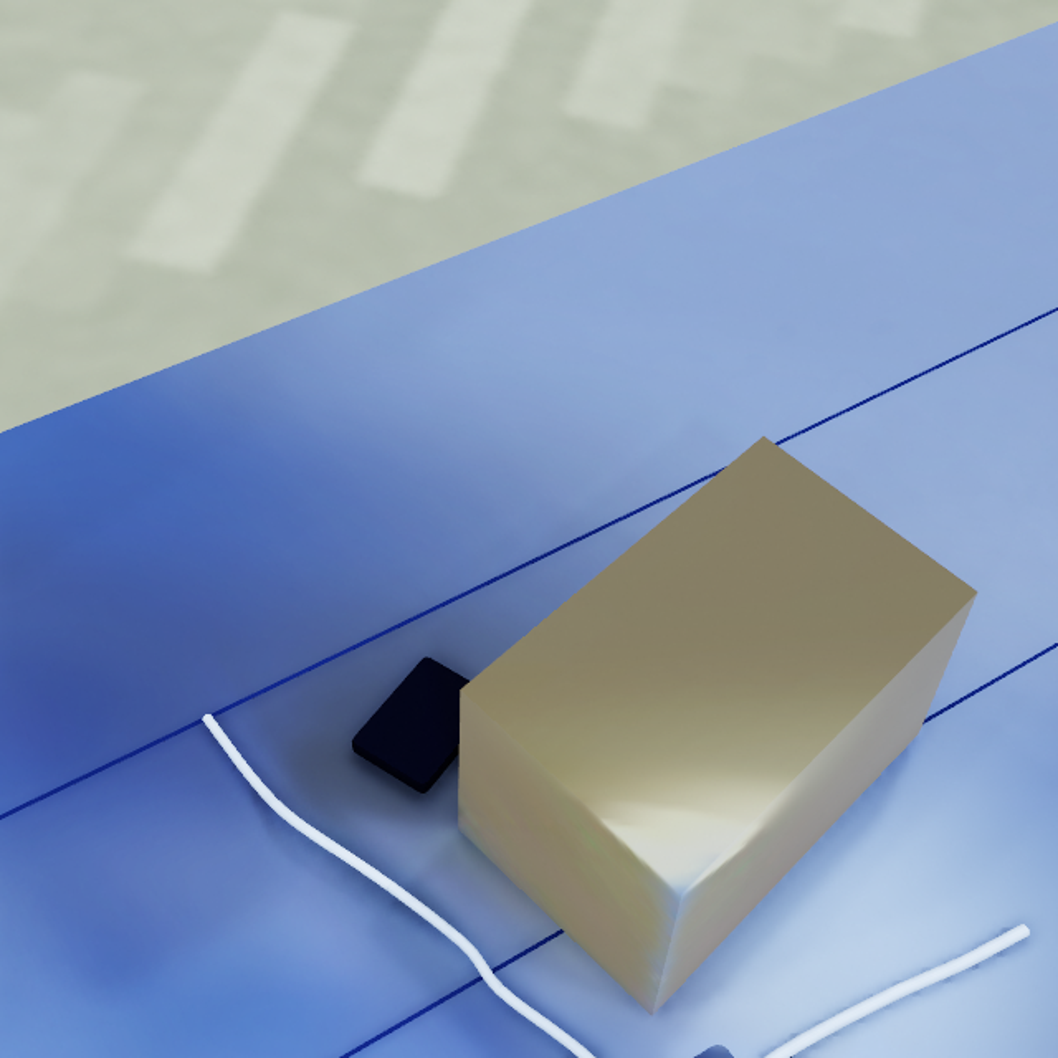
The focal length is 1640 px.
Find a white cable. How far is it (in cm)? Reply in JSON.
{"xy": [911, 987], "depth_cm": 80.9}
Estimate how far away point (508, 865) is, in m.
0.835
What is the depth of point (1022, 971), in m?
0.824
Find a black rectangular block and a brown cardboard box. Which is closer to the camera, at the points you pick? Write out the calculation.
Black rectangular block: pixel (390, 736), depth ~ 88.1 cm
Brown cardboard box: pixel (667, 800), depth ~ 72.8 cm
Comparison: 72.8 < 88.1
Answer: brown cardboard box
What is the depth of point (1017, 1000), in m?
0.814
